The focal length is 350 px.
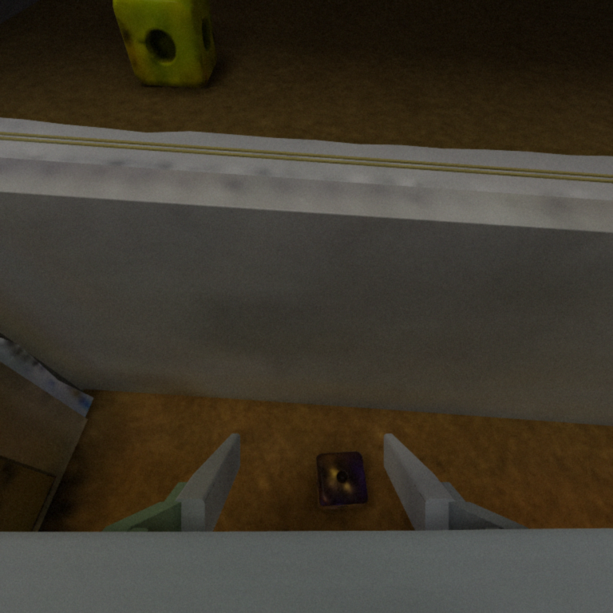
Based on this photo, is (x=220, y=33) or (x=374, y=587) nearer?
(x=374, y=587)

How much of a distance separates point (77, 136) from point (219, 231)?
0.083 m

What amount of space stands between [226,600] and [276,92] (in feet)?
0.684

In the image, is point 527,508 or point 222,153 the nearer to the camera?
point 222,153

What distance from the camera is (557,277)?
15.7cm

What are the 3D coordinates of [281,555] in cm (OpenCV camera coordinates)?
(-0.6, 5.8, 8.3)

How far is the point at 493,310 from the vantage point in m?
0.183

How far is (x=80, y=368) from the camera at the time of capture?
29.7 centimetres

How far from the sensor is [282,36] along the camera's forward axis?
23.3 centimetres

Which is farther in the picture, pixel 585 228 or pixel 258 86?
pixel 258 86

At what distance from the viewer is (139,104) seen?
17.5 cm

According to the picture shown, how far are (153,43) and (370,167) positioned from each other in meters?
0.129

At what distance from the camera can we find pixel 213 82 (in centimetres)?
19.1

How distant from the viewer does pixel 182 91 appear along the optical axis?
0.184 metres

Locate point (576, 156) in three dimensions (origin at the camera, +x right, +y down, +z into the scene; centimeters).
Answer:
(12.6, -7.0, 16.4)

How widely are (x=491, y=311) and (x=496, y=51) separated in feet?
0.582

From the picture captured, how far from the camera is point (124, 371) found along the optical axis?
29.6 centimetres
